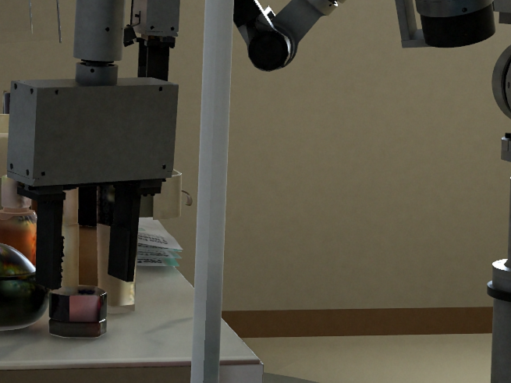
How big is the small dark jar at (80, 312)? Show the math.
Real span ≈ 5.0 cm
Edge pixels: (49, 312), (106, 312)
Span in the image = 106 - 49 = 57 px
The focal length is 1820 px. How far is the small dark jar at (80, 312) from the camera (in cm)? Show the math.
Distance from the camera = focal length · real span / span in the image = 1820 · 5.0 / 57 = 159.6 cm
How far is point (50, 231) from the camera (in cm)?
154.4
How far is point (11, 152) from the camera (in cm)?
153.5
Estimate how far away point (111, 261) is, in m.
1.607
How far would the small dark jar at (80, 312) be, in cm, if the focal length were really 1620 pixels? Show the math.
Distance from the camera = focal length · real span / span in the image = 1620 · 5.0 / 57 = 142.1 cm
